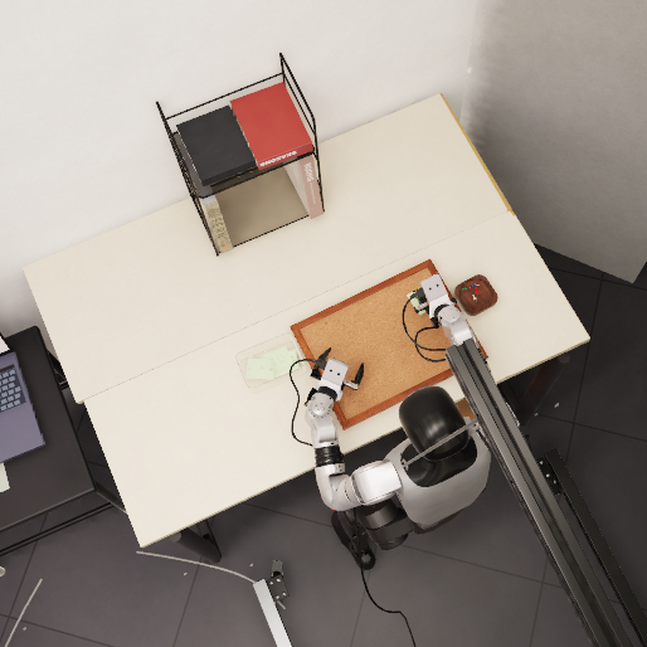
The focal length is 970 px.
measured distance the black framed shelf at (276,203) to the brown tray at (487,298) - 0.61 m.
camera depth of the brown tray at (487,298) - 2.43 m.
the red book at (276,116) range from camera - 2.26 m.
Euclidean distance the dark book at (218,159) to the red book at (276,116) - 0.17 m.
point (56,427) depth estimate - 2.55 m.
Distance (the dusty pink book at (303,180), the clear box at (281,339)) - 0.39 m.
